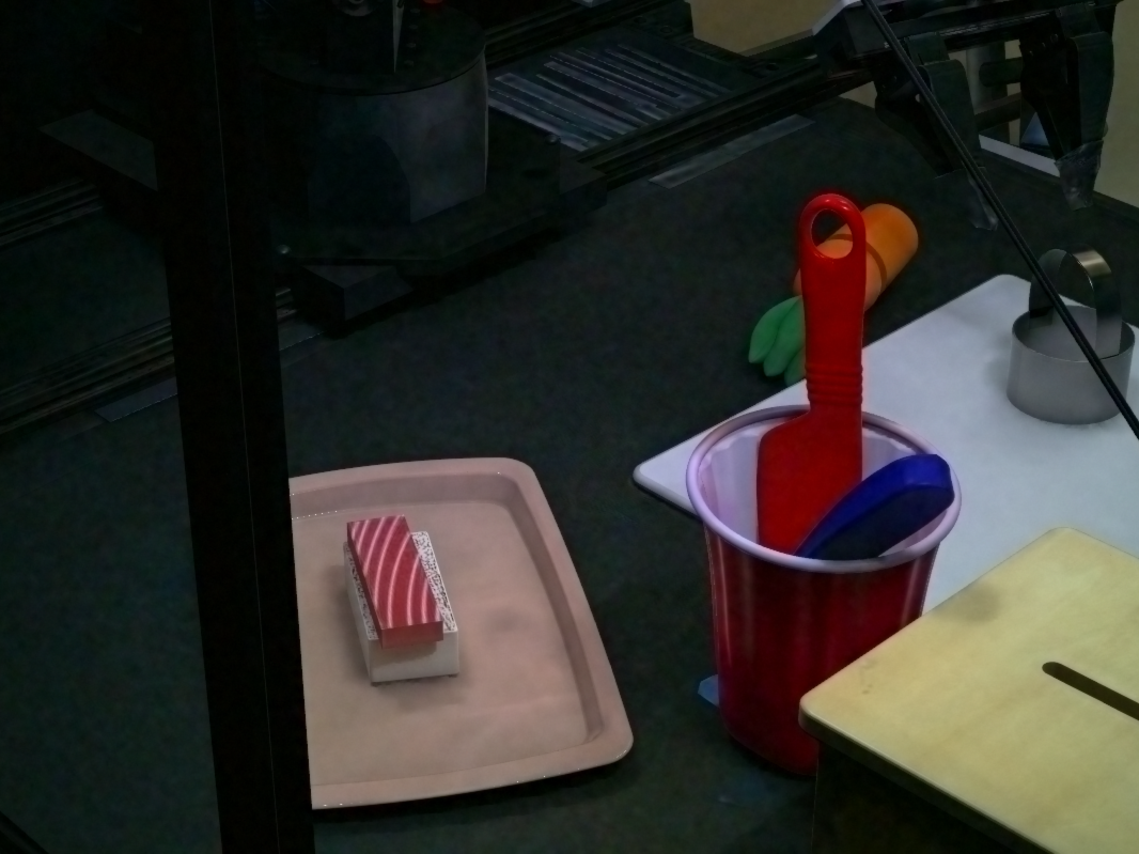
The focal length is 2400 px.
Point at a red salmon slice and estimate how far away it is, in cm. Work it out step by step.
Location: (404, 584)
Edge pixels: (363, 591), (425, 571)
Span in pixels = √((425 − 363)² + (591 − 571)²) = 65 px
Actual span ≈ 2.6 cm
Depth = focal length × actual span / span in pixels = 2400 × 2.6 / 65 = 96.0 cm
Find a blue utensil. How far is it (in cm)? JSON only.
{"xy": [893, 493], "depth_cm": 79.8}
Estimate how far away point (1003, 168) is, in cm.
135.9
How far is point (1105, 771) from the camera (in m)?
0.735
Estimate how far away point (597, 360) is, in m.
1.181
